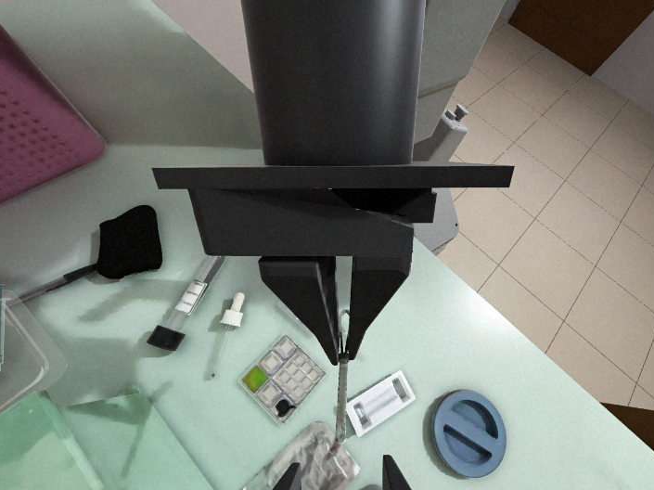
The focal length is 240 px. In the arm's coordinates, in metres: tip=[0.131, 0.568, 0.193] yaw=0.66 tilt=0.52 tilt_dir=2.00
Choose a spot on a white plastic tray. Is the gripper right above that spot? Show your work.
White plastic tray: pixel (364, 418)
Where the gripper would land: (327, 394)
Gap right in the picture: about 0.044 m
Gap up in the picture: about -0.027 m
Picture right, in the arm's axes = (cos(yaw), sin(yaw)) = (cos(0.66), sin(0.66)) = (0.790, 0.613)
Picture up, in the arm's axes = (-sin(yaw), cos(yaw)) = (-0.613, 0.790)
Move = gap right * picture right + gap up * picture up = 0.044 * (0.790, 0.613) + (-0.027) * (-0.613, 0.790) = (0.051, 0.006) m
New position = tip + move = (0.131, 0.568) + (0.051, 0.006) = (0.182, 0.574) m
Length of the move = sqrt(0.051^2 + 0.006^2) = 0.051 m
Lined up (within 0.02 m)? 0.051 >= 0.02, so no
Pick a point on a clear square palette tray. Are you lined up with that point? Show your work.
Clear square palette tray: pixel (298, 377)
Where the gripper would land: (327, 394)
Gap right in the picture: about -0.037 m
Gap up in the picture: about 0.020 m
Picture right, in the arm's axes = (cos(yaw), sin(yaw)) = (cos(0.66), sin(0.66)) = (0.790, 0.613)
Picture up, in the arm's axes = (-sin(yaw), cos(yaw)) = (-0.613, 0.790)
Move = gap right * picture right + gap up * picture up = -0.037 * (0.790, 0.613) + 0.020 * (-0.613, 0.790) = (-0.041, -0.007) m
New position = tip + move = (0.131, 0.568) + (-0.041, -0.007) = (0.090, 0.561) m
Length of the move = sqrt((-0.041)^2 + (-0.007)^2) = 0.042 m
Lined up (within 0.02 m)? 0.042 >= 0.02, so no
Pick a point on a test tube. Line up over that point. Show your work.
Test tube: pixel (179, 315)
Where the gripper would land: (327, 394)
Gap right in the picture: about -0.177 m
Gap up in the picture: about 0.088 m
Picture right, in the arm's axes = (cos(yaw), sin(yaw)) = (cos(0.66), sin(0.66)) = (0.790, 0.613)
Picture up, in the arm's axes = (-sin(yaw), cos(yaw)) = (-0.613, 0.790)
Move = gap right * picture right + gap up * picture up = -0.177 * (0.790, 0.613) + 0.088 * (-0.613, 0.790) = (-0.194, -0.039) m
New position = tip + move = (0.131, 0.568) + (-0.194, -0.039) = (-0.063, 0.529) m
Length of the move = sqrt((-0.194)^2 + (-0.039)^2) = 0.198 m
Already lined up (within 0.02 m)? 0.198 >= 0.02, so no
